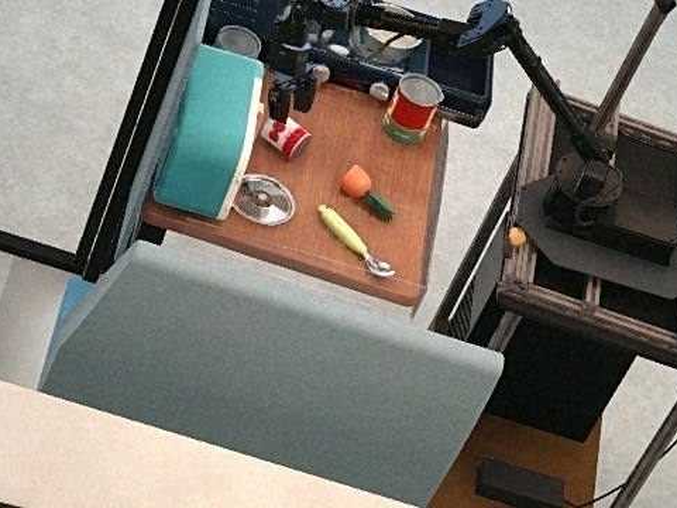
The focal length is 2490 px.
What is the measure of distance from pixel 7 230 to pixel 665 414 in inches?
47.78

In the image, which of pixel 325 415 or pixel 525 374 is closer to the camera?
pixel 325 415

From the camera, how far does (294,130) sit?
354.5 centimetres

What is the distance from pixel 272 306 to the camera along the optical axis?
325.1 cm

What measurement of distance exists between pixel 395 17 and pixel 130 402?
0.647 metres

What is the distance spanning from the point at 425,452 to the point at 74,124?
1.344 m

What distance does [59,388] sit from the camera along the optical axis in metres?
3.417

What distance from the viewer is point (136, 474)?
304.4 centimetres

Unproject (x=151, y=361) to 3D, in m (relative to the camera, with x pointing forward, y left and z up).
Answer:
(3.342, 0.251, -0.145)

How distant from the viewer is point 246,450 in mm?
3461

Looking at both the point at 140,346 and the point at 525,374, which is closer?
the point at 140,346

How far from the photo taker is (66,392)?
3.422m

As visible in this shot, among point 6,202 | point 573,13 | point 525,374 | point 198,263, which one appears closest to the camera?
point 198,263

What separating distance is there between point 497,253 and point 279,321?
29.94 inches

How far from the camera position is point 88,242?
165.10 inches

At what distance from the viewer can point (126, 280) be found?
10.647 ft

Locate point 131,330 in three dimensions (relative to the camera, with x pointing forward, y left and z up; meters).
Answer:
(3.304, 0.274, -0.102)

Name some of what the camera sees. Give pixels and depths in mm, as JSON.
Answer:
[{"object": "red tomato sauce can", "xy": [419, 100], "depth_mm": 3625}, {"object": "spoon", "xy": [327, 213], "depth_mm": 3490}, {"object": "silver lid", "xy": [264, 201], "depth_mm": 3484}]
